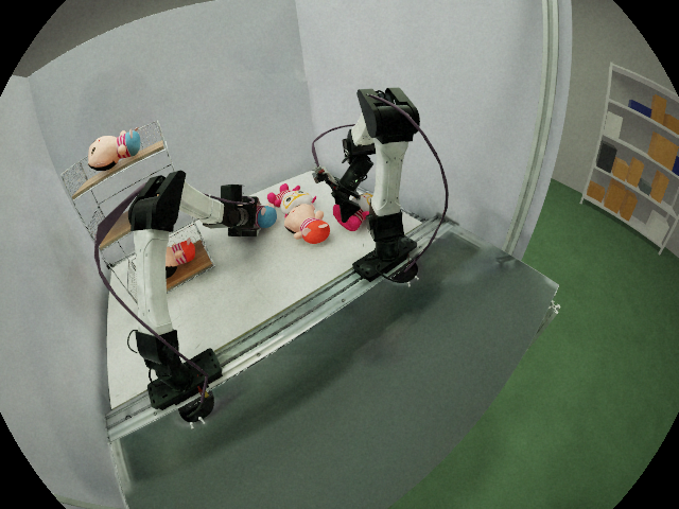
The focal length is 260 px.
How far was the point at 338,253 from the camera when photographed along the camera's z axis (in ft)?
2.523

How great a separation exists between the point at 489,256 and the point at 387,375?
487 mm

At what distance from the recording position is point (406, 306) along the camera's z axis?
594mm

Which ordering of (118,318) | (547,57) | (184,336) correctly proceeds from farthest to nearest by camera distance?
(118,318) → (184,336) → (547,57)

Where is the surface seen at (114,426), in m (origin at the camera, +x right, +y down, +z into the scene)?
(-0.557, 0.426, 0.356)

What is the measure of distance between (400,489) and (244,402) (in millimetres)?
341

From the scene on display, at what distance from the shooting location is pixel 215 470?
0.324m

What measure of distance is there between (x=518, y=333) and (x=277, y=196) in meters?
0.937

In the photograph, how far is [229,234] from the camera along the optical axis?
0.827m

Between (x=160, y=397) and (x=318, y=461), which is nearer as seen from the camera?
(x=318, y=461)

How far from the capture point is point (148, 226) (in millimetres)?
369

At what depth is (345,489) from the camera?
304 mm

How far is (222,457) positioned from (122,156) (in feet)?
2.499

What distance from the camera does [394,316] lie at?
57.8 cm

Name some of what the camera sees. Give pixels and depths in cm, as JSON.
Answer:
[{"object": "boy stuffed toy", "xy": [106, 146], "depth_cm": 43.5}]

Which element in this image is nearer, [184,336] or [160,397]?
[160,397]

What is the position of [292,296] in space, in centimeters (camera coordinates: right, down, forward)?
(-12.3, 10.9, 65.7)

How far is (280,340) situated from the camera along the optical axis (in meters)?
0.553
